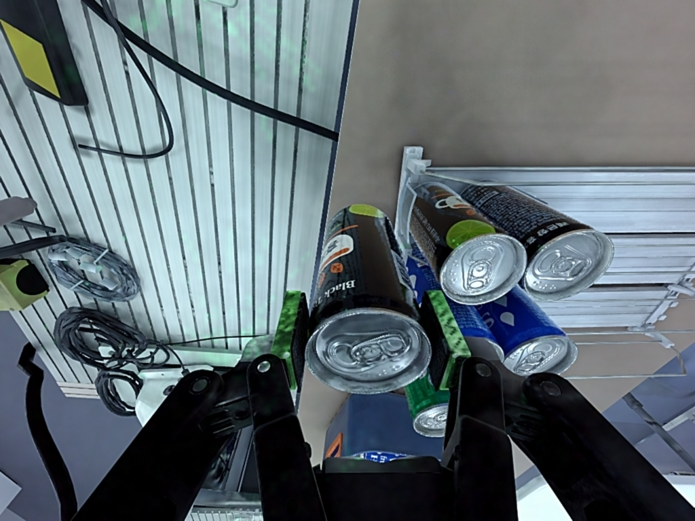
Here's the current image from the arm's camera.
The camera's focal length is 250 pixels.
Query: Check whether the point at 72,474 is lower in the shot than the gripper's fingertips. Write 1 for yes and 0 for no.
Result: 1
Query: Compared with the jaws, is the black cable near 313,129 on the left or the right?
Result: left
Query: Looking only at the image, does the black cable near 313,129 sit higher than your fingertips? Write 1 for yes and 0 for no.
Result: 1
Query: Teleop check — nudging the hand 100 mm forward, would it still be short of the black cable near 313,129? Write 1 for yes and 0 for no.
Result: 1
